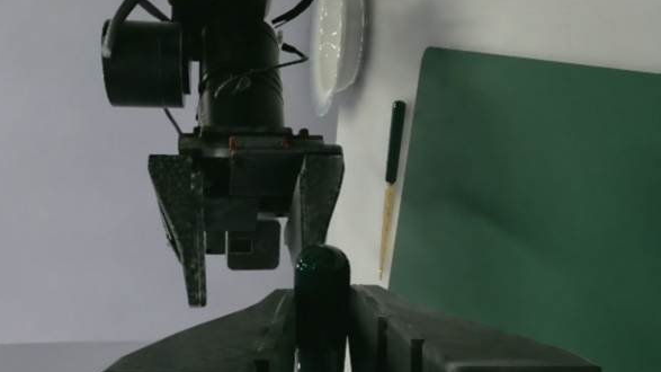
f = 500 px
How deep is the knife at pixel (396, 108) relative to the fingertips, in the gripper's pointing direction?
332 millimeters
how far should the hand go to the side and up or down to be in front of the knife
Right: 87 millimeters, then up: 137 millimeters
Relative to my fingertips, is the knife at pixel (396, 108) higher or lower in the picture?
Higher
